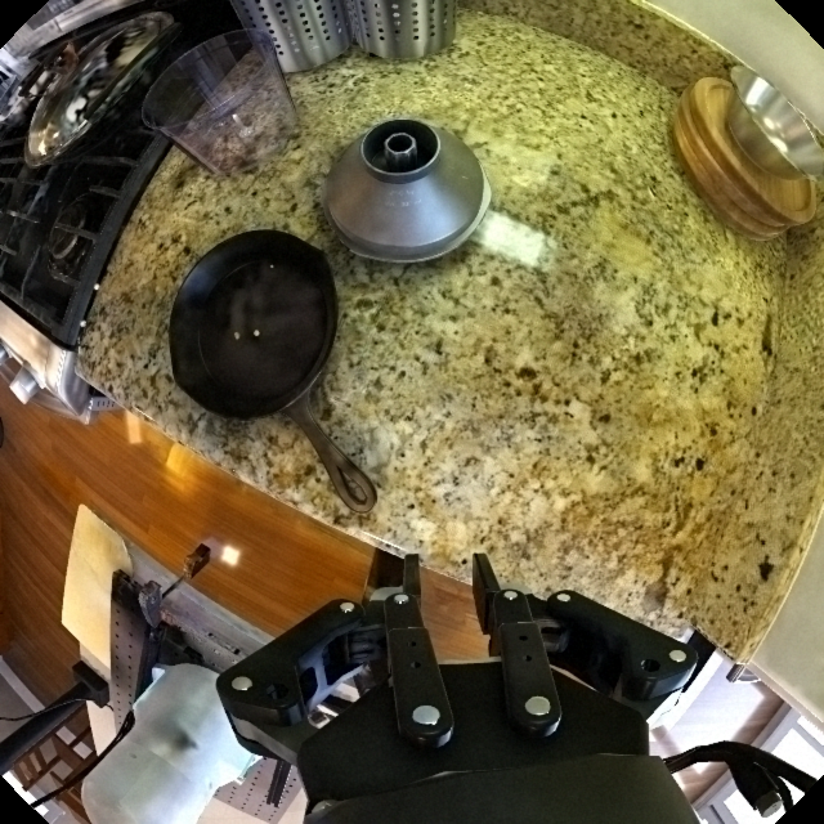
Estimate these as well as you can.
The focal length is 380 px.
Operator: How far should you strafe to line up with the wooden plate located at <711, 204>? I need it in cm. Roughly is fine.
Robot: Right: 31 centimeters
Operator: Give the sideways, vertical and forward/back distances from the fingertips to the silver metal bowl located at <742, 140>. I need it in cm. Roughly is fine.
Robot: Right: 29 centimeters, up: 33 centimeters and forward: 5 centimeters
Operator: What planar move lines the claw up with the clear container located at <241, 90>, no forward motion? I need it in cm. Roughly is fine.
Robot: Left: 15 centimeters and up: 32 centimeters
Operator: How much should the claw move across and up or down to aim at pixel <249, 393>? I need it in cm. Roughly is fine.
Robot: Left: 15 centimeters and up: 8 centimeters
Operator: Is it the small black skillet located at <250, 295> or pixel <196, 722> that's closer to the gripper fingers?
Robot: The small black skillet
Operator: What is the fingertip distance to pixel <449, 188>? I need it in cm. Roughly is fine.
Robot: 25 centimeters
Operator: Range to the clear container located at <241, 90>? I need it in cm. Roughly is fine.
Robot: 20 centimeters
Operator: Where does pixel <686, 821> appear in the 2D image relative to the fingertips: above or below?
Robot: Below
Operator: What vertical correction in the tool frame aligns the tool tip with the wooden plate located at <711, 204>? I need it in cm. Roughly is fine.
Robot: Up: 29 centimeters
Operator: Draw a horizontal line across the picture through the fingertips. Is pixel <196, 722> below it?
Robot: Yes
